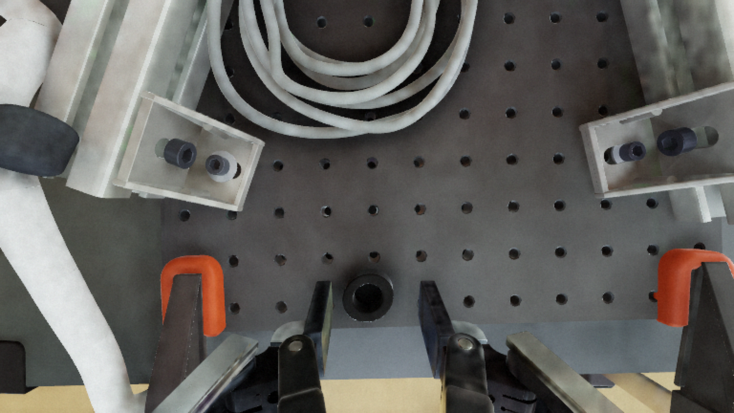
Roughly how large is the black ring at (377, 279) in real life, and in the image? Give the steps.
Physical size ≈ 2.6 cm
Opposite edges: (367, 268), (367, 322)
Size in pixels = 322 − 268 = 54 px
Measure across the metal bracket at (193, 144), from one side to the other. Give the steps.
Physical size ≈ 3.9 cm
Opposite edges: (176, 198), (204, 114)
Size in pixels = √((204 − 176)² + (198 − 114)²) = 89 px
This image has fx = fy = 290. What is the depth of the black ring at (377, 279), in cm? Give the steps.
Depth = focal length × physical size ÷ size in pixels = 290 × 2.6 ÷ 54 = 14.0 cm
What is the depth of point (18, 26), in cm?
11.3
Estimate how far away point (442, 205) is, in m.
0.16
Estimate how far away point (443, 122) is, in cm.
15.7
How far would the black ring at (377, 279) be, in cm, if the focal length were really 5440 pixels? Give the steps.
Depth = focal length × physical size ÷ size in pixels = 5440 × 2.6 ÷ 54 = 261.9 cm
